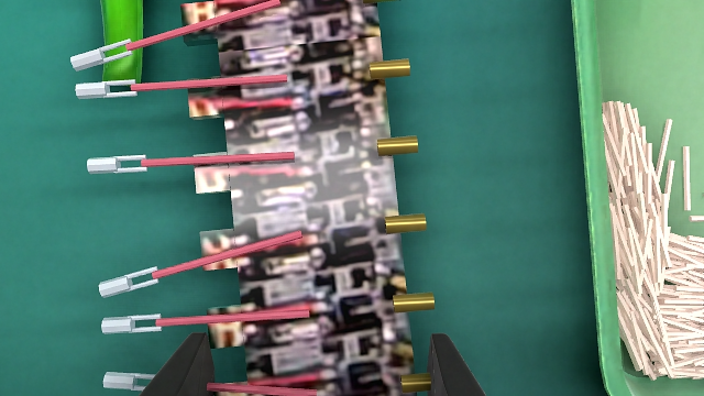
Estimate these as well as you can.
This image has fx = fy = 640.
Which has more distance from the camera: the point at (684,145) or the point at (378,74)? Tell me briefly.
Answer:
Farther: the point at (684,145)
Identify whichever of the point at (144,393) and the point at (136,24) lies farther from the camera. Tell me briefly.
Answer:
It would be the point at (136,24).
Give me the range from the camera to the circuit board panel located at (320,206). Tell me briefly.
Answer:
The circuit board panel located at (320,206) sits about 13.2cm away.
